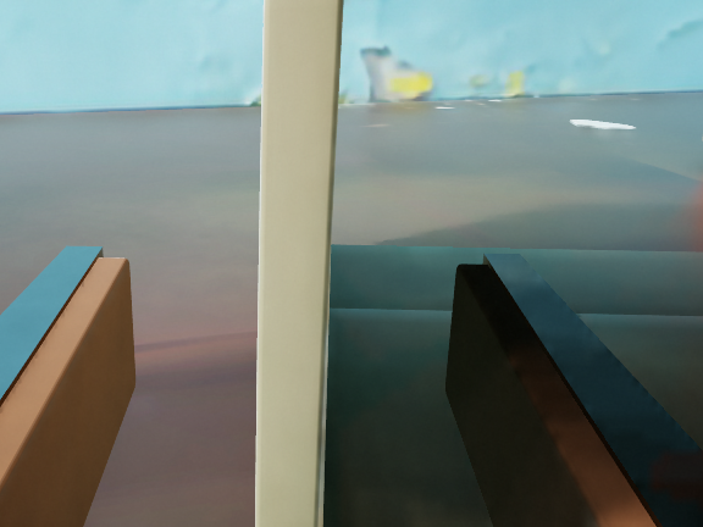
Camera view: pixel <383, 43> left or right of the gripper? right
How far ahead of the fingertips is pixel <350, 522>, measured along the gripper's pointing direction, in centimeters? 1.9 centimeters
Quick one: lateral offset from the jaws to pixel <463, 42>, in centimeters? right: 10.2 centimeters
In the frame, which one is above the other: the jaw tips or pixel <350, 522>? the jaw tips
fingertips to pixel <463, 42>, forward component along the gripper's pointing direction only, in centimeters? 42.8 centimeters
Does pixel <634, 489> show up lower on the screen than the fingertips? yes
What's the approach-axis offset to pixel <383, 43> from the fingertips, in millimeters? 415 millimeters
